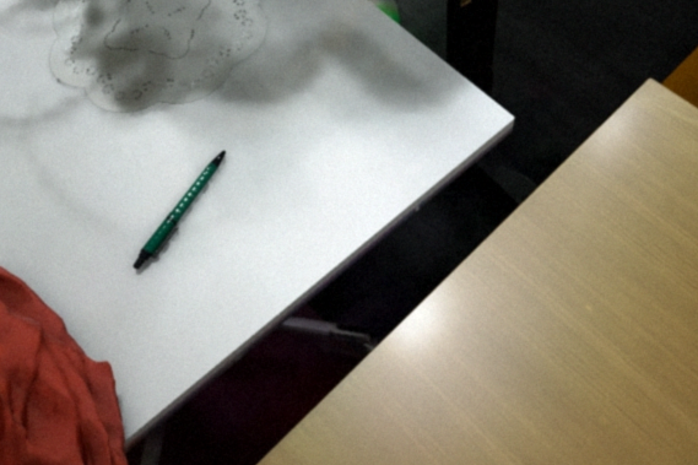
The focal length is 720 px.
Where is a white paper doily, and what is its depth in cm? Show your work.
Pixel: (221, 14)
Opposite edges: (55, 41), (262, 10)
Size in pixels = sqrt((262 - 55)^2 + (41 - 10)^2) = 209 px
True size: about 23.3 cm
Distance from the camera = focal length * true size / size in pixels = 720 * 23.3 / 209 = 80.3 cm
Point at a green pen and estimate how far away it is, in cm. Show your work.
Pixel: (146, 250)
Opposite edges: (136, 269), (225, 154)
Size in pixels = sqrt((225 - 136)^2 + (269 - 154)^2) = 145 px
True size: about 14.0 cm
Distance from the camera = focal length * true size / size in pixels = 720 * 14.0 / 145 = 69.5 cm
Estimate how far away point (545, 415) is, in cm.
58.9
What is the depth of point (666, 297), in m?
0.632
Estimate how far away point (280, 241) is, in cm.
67.8
